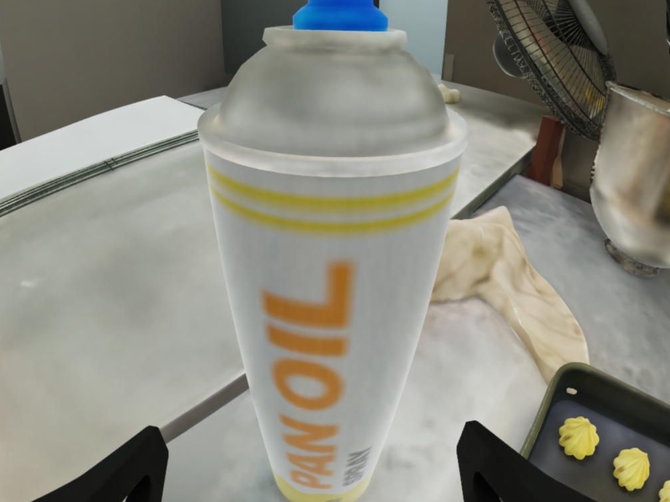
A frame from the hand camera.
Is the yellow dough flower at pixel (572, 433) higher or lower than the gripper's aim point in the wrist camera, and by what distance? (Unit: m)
Around 0.113 meters down, I think.

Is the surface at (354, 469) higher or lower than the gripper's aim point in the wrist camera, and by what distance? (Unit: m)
Around 0.063 meters down, I think.

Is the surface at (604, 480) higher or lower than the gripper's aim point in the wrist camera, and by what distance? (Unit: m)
Around 0.137 meters down, I think.

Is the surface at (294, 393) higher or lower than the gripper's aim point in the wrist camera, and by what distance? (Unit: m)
Around 0.008 meters up, I think.

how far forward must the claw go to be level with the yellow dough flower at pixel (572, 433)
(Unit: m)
About 0.066 meters, forward only.

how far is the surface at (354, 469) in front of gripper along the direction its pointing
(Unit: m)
About 0.032 meters along the axis.

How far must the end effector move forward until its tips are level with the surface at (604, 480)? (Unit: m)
I'd say 0.029 meters.

